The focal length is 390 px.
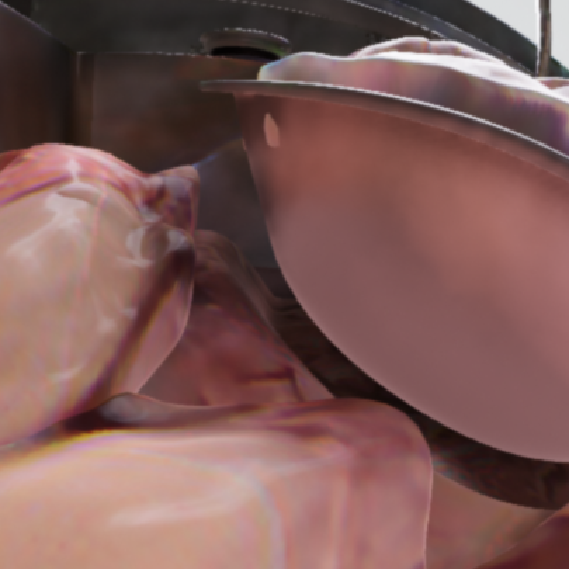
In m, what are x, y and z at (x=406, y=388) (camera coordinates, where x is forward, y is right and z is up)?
(0.137, 0.047, -0.037)

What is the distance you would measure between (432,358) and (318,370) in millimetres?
81

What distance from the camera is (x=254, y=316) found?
139mm

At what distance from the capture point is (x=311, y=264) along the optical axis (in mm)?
147

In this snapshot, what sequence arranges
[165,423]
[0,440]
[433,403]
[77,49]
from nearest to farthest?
1. [0,440]
2. [165,423]
3. [433,403]
4. [77,49]

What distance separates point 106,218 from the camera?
0.092 m

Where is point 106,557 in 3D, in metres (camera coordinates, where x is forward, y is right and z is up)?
(0.027, -0.016, -0.026)

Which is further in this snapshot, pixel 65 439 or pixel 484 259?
pixel 484 259

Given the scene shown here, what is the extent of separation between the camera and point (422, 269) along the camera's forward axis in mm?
102

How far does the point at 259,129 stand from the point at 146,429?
113 millimetres

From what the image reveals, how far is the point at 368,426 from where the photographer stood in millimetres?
67

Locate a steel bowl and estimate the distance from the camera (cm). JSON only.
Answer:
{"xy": [564, 287], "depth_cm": 7.6}

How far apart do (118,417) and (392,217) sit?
8.3 centimetres

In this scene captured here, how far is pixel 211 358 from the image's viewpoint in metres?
0.113

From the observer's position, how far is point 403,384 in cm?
13.7

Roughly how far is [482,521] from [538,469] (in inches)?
3.70

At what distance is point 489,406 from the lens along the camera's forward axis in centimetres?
11.2

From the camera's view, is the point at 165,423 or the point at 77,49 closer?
the point at 165,423
